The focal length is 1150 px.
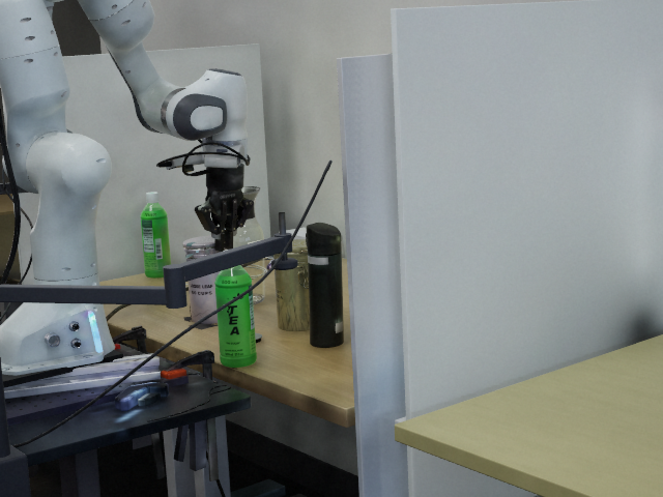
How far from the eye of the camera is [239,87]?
2205 mm

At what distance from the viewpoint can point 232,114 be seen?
2.205m

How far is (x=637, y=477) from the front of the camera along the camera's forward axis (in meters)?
1.488

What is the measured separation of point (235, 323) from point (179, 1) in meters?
1.791

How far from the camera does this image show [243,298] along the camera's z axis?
2.026m

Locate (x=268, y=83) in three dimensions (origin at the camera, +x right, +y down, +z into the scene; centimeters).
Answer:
(-17.7, -46.7, 325.2)

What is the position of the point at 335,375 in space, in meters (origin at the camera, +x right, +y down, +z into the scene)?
(0.006, 0.218, 1.980)

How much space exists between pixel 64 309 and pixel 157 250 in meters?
0.862

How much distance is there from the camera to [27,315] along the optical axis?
1939 mm

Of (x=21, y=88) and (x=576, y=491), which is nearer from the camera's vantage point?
(x=576, y=491)

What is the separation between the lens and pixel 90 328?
6.444 ft

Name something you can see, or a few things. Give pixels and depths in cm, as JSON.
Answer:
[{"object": "green tea bottle", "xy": [156, 228], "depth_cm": 279.1}, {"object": "black thermos bottle", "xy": [324, 281], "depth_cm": 211.7}]

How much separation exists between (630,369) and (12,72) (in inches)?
44.54

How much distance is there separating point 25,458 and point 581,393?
2.804 ft

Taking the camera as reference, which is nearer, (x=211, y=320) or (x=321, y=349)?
(x=321, y=349)

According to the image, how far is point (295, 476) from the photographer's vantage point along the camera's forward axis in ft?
11.311

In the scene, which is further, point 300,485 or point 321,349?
point 300,485

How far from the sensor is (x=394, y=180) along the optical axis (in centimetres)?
175.9
